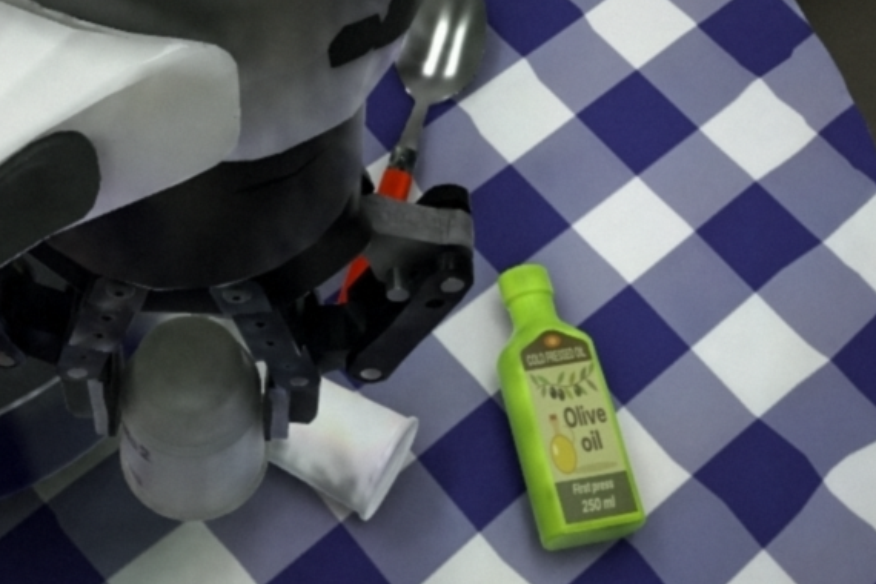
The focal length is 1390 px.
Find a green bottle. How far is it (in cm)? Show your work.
Pixel: (564, 435)
Endpoints: (521, 266), (597, 542)
Apparent span = sqrt((597 - 521)**2 + (542 - 266)**2) = 286 px
Actual span ~ 12.2 cm
Depth = focal length * actual span / apparent span = 1390 * 12.2 / 286 = 59.3 cm
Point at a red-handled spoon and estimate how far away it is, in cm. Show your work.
Pixel: (455, 20)
Endpoints: (395, 70), (454, 95)
Apparent span = sqrt((454 - 395)**2 + (95 - 70)**2) = 64 px
Actual span ~ 3.1 cm
Depth = focal length * actual span / apparent span = 1390 * 3.1 / 64 = 67.3 cm
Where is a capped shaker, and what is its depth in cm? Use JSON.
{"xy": [171, 420], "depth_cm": 36.9}
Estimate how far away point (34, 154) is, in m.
0.198
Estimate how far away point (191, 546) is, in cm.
56.3
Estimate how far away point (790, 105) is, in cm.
68.5
